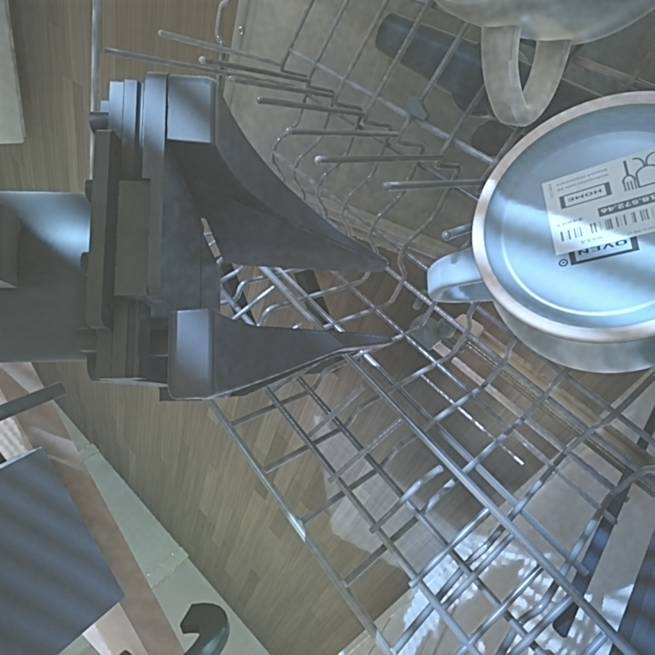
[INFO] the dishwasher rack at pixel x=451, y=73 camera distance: 26.7 cm.
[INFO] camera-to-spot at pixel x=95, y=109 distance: 28.8 cm.
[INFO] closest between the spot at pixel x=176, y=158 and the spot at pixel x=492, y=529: The spot at pixel x=176, y=158.
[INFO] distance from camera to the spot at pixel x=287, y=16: 38.4 cm.
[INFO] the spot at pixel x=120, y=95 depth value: 11.4 cm.
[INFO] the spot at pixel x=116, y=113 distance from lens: 11.4 cm.
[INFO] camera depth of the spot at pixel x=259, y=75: 41.3 cm.
